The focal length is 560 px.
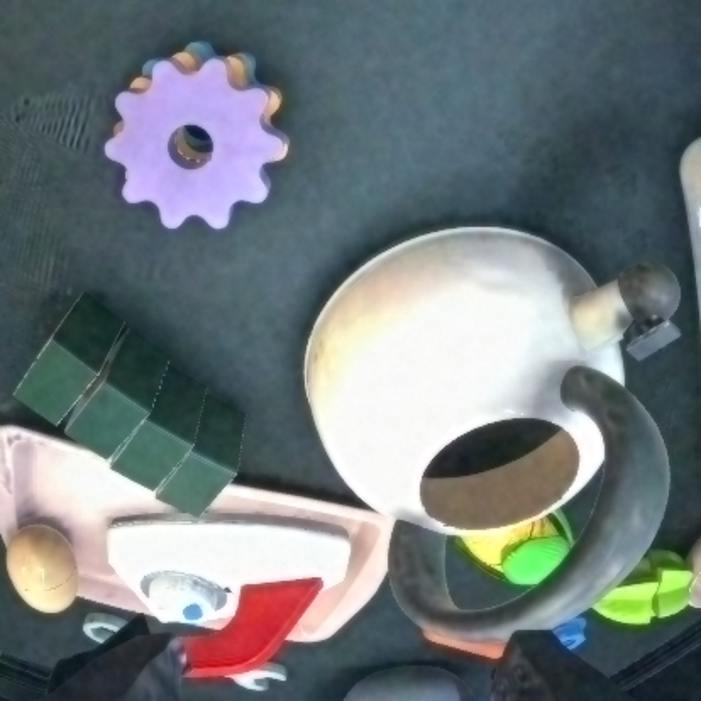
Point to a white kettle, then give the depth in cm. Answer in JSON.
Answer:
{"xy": [439, 341], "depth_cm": 15.8}

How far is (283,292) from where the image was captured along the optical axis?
0.206m

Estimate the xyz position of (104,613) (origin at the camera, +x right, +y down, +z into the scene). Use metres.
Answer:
(-0.174, 0.188, 0.337)

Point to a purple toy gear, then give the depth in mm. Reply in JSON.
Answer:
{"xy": [144, 119], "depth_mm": 139}

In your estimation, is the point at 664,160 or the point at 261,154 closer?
the point at 261,154

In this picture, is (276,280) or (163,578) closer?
(276,280)

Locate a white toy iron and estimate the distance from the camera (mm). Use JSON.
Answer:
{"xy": [310, 556], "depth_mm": 261}

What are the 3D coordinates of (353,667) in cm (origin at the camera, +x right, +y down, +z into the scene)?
(0.3, 25.6, 39.8)

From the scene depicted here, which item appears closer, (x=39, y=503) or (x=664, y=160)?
(x=664, y=160)

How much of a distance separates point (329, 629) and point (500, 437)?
7.13 inches

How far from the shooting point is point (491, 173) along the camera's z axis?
0.184 meters

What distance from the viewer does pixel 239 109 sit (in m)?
0.139

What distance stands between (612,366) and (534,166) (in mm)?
75

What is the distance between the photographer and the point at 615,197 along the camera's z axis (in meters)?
0.190

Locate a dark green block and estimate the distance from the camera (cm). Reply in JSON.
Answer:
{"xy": [107, 397], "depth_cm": 18.3}

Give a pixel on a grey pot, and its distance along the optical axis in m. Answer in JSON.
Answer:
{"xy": [449, 695], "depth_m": 0.359}

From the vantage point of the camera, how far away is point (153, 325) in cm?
21.1

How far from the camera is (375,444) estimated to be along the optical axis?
0.170 meters

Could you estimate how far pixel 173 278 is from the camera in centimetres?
20.0

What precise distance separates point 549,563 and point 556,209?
171 millimetres

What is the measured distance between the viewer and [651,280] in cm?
13.9

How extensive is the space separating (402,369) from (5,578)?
0.342 meters
